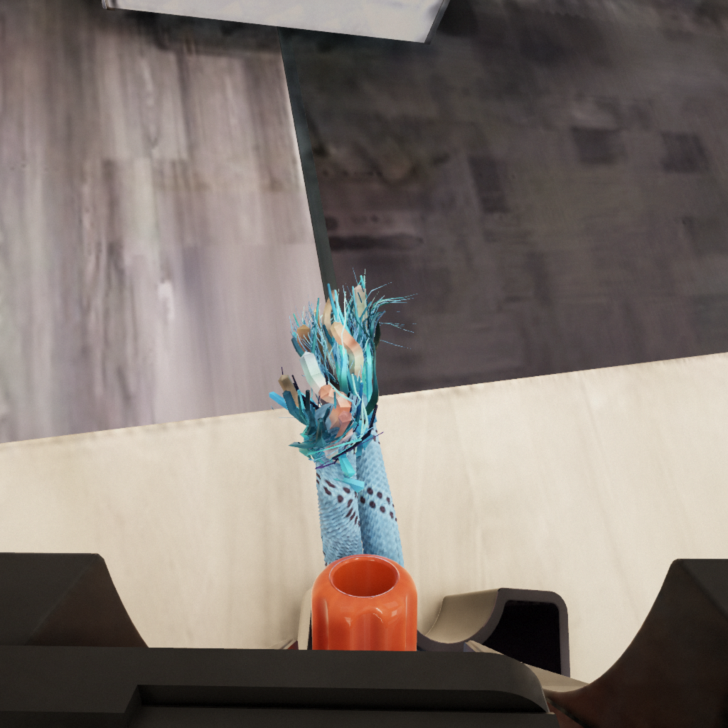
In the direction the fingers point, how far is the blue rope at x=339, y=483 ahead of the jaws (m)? About 0.019 meters.
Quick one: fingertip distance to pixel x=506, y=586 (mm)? About 122 millimeters.
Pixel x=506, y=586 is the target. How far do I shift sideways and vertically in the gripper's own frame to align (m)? Right: 0.061 meters / down: 0.058 meters.
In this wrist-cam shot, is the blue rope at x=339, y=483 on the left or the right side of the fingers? Left.
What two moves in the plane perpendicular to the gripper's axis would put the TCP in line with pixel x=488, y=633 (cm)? Right: 3.8 centimeters / down: 2.2 centimeters.
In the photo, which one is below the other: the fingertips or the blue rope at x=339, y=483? The fingertips.
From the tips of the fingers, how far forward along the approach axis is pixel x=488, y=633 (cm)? About 2.8 centimeters.
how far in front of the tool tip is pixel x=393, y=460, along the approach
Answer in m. About 0.109 meters.
